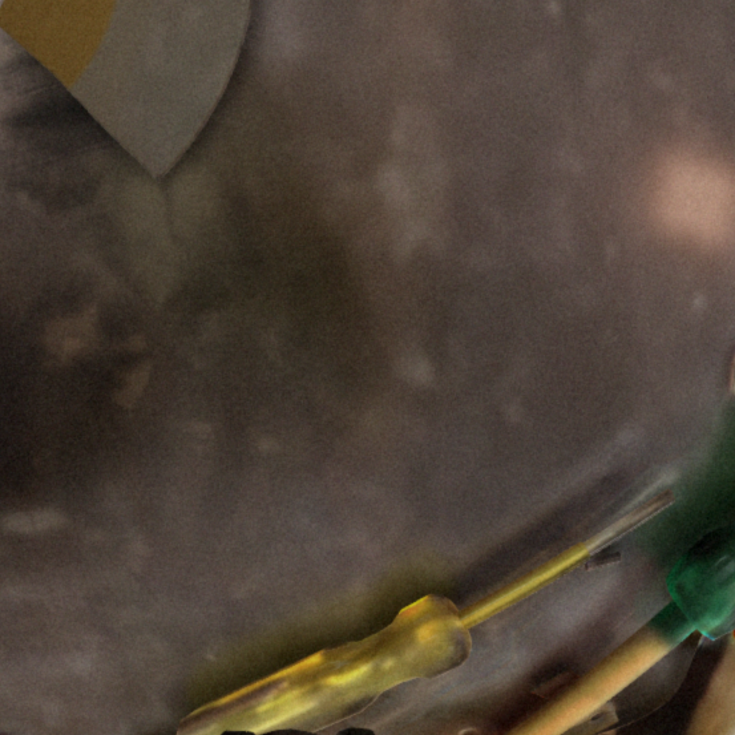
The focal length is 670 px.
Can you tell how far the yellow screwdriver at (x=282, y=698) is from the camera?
13.3 cm or so.

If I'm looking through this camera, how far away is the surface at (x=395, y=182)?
Roughly 11.1 cm from the viewpoint.

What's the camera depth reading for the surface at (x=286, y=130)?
Somewhere near 10.6 cm.

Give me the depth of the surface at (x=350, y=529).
Roughly 13.3 cm from the viewpoint.

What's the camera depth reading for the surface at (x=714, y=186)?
It's roughly 11.6 cm from the lens.

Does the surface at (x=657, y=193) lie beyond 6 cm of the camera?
yes

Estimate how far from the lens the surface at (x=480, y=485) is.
It's roughly 13.3 cm from the lens.

